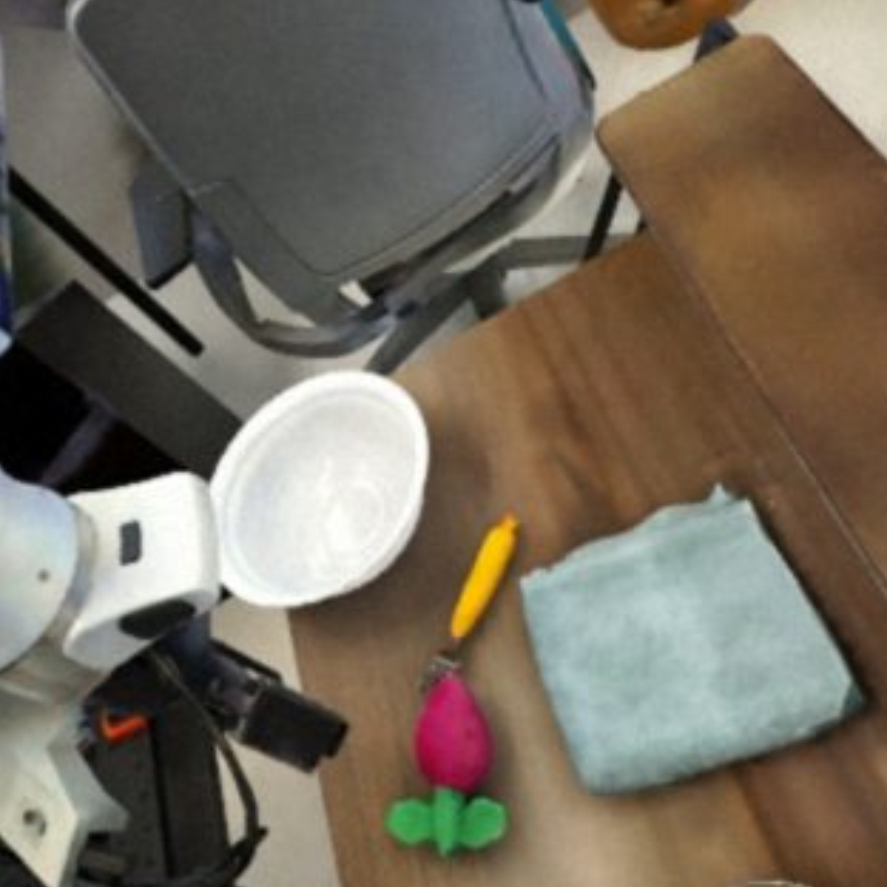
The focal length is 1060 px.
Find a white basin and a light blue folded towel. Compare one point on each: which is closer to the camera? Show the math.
White basin: at (334, 524), depth ≈ 89.9 cm
Light blue folded towel: at (715, 686), depth ≈ 65.6 cm
Depths: 65.6 < 89.9
Closer: light blue folded towel
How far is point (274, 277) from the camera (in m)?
1.395
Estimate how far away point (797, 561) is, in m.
0.692
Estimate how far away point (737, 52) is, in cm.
77.0
